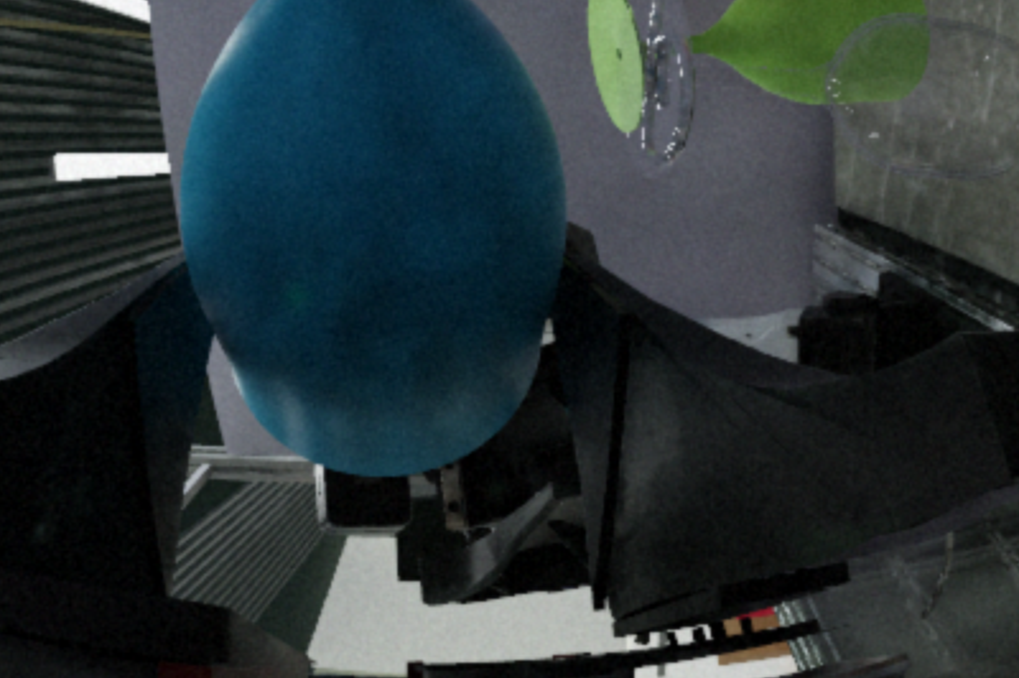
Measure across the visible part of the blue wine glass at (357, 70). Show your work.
Real span ≈ 4.9 cm
Endpoints: (212, 70), (527, 70)
Span in the image = 527 - 212 = 315 px
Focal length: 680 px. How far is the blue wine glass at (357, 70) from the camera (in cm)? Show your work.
Distance = focal length * real span / span in the image = 680 * 4.9 / 315 = 10.6 cm
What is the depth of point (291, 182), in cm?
9.1
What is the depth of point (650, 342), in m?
0.10
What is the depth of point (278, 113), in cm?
8.8
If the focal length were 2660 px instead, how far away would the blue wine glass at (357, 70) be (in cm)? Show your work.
Distance = focal length * real span / span in the image = 2660 * 4.9 / 315 = 41.4 cm
